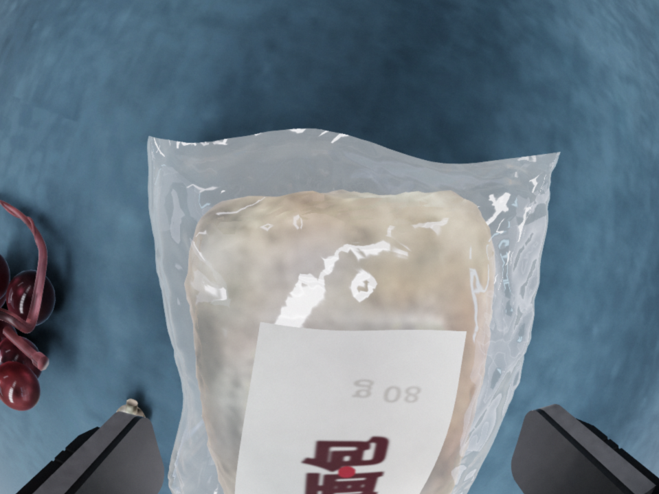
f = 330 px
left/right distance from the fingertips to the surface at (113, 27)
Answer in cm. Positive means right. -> -9.2
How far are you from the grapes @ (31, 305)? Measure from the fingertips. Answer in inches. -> 4.4
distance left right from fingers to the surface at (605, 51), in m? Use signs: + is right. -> 0.131
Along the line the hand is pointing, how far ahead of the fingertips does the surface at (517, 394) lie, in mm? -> 44
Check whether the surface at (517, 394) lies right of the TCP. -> yep
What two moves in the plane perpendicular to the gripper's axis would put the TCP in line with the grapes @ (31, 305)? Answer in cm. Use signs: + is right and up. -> (-10.8, 2.2)
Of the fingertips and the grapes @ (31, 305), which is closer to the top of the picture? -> the grapes @ (31, 305)
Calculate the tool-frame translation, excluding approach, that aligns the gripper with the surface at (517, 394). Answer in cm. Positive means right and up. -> (7.6, -2.0)
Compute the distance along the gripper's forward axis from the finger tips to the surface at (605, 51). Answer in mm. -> 44
